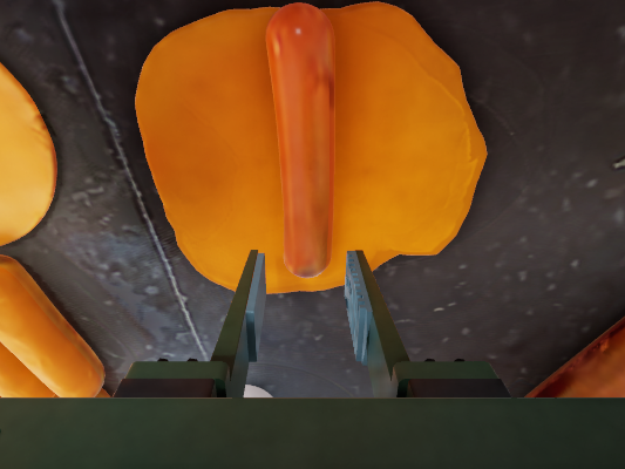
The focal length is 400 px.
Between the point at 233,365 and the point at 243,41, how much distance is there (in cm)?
12.1

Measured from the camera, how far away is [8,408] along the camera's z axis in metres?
0.086

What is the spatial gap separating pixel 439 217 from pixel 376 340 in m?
0.092

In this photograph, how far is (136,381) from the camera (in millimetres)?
97

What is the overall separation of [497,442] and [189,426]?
63 mm

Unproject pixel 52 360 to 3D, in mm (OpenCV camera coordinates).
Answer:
(-163, 79, 245)

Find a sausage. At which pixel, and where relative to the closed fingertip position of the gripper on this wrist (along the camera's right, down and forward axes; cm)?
(303, 76), offset (0.0, -7.3, -4.5)

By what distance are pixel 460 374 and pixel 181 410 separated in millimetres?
68

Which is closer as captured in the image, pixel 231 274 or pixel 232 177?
pixel 232 177

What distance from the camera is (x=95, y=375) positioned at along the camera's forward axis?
0.273 meters

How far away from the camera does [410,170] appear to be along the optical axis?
0.606 ft

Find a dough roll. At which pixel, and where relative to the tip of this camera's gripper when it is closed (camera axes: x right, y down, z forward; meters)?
[40,337], offset (-0.162, 0.044, 0.053)

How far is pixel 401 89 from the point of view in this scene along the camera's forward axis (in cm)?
16.4

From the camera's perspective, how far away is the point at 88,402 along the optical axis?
0.088 metres

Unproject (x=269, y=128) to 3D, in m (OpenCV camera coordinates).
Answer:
(-0.019, -0.047, 0.175)

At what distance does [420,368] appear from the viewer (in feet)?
0.339

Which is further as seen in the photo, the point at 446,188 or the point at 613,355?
the point at 613,355

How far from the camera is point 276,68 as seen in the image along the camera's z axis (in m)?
0.142

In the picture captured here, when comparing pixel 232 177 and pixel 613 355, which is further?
pixel 613 355
